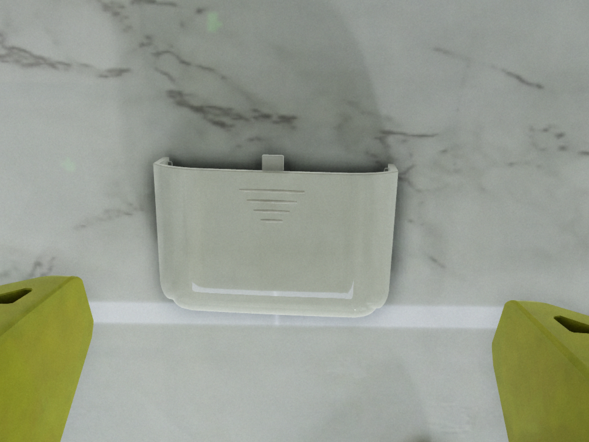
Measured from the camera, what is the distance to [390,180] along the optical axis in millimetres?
116

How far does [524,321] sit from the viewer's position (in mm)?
87

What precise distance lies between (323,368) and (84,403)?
6.8 cm

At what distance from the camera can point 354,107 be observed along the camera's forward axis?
0.400ft

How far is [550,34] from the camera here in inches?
4.53

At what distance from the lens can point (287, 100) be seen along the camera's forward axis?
0.402 feet

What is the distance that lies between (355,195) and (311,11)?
4.1cm

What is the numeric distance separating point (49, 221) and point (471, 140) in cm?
10.4

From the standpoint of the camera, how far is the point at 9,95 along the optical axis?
12.6cm

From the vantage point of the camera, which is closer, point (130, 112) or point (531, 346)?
point (531, 346)

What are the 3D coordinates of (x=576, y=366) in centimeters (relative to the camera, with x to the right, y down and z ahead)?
(3.7, 1.9, 7.1)

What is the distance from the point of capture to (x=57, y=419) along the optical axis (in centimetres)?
8.9

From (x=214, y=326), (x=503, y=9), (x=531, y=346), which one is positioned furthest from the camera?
(x=214, y=326)

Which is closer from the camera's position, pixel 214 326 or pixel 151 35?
pixel 151 35

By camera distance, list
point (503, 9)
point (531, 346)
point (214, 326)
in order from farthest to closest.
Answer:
point (214, 326), point (503, 9), point (531, 346)

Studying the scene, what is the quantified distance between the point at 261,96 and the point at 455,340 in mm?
78

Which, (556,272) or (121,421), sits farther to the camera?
(121,421)

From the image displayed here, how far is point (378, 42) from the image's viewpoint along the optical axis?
4.63 inches

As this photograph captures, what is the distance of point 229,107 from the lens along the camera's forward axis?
12.4 centimetres

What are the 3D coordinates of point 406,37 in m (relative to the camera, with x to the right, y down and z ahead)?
(0.024, -0.040, 0.117)

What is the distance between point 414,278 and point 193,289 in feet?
0.177

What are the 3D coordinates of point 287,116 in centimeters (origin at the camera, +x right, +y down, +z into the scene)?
(-0.2, -2.4, 12.3)

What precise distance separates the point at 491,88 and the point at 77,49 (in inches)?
3.66
